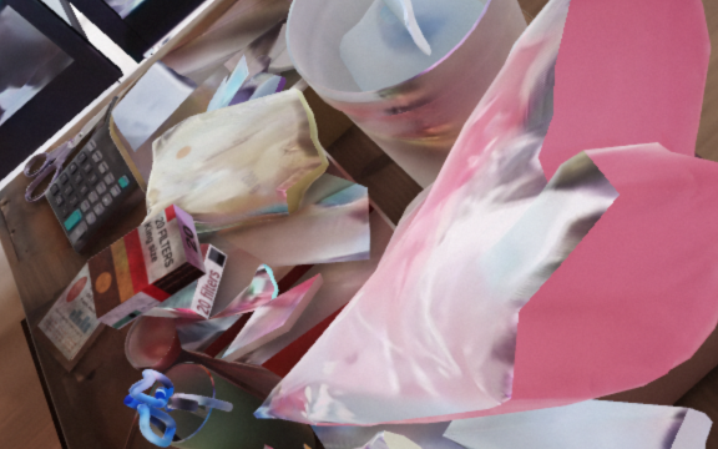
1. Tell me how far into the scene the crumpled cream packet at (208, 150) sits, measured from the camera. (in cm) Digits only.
76.7
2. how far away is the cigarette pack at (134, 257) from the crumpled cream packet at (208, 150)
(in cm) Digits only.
11.4
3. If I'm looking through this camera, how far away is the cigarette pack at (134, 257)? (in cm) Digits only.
71.0
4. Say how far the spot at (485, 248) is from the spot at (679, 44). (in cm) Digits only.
15.2
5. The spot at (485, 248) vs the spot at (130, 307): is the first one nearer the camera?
yep
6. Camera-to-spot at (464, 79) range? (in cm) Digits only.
62.8
